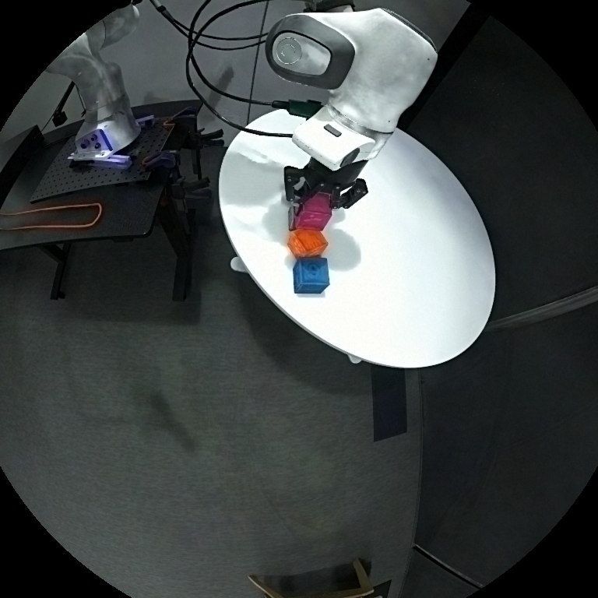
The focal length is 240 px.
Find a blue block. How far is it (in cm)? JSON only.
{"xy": [312, 278], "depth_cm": 41.7}
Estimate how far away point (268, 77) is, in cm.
94.7
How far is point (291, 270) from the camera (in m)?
0.469
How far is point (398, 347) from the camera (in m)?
0.476
